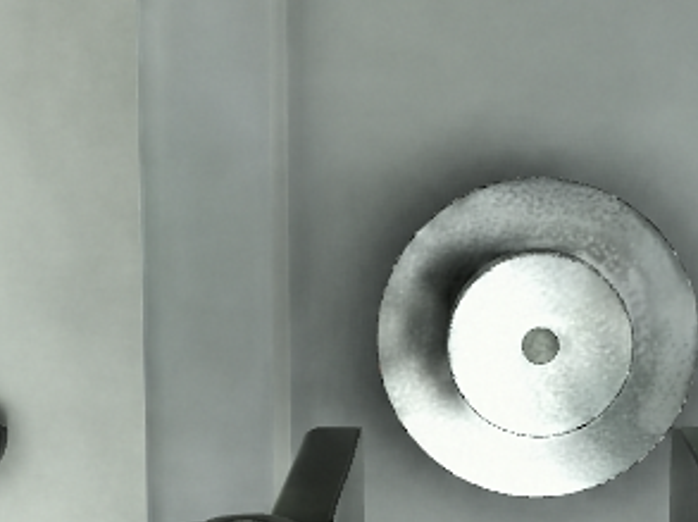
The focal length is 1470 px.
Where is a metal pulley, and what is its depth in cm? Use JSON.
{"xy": [515, 337], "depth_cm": 19.5}
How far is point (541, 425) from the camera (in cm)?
19.6
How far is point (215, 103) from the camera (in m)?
0.204
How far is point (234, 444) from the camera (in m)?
0.210
